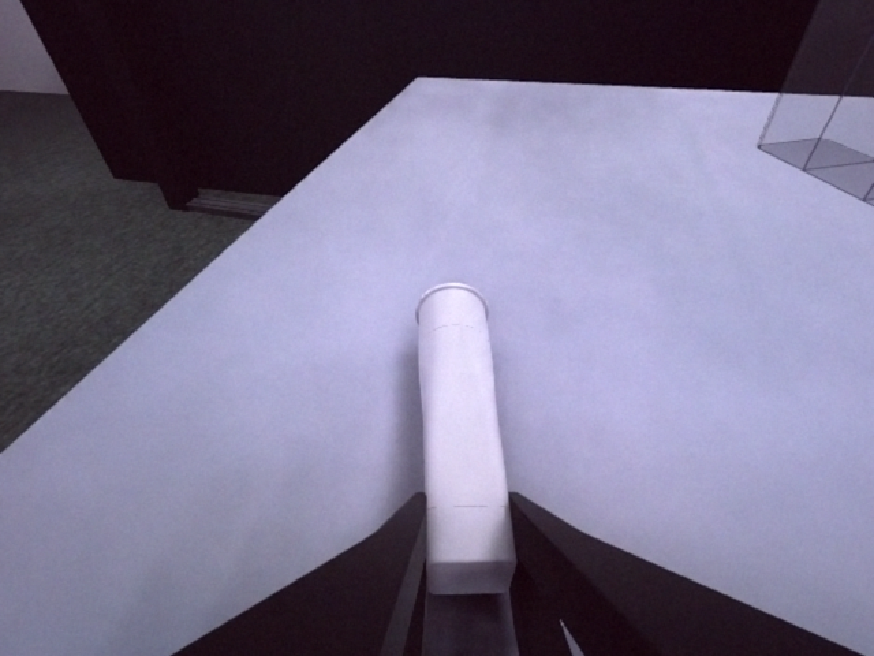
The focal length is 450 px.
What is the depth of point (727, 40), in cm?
99.6
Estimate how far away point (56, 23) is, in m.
1.330
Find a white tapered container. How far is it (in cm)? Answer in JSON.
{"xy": [445, 354], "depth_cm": 12.8}
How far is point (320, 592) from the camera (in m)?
0.050
